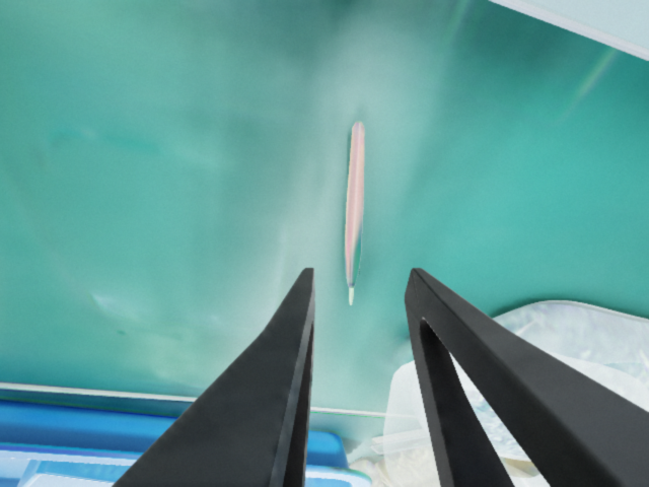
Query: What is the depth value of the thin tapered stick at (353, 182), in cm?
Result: 8.8
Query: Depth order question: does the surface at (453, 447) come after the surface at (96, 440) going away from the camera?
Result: no
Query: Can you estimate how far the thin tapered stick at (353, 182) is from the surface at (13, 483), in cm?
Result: 49.2
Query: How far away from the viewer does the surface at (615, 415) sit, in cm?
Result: 3.3
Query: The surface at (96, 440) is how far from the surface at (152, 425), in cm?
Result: 3.1
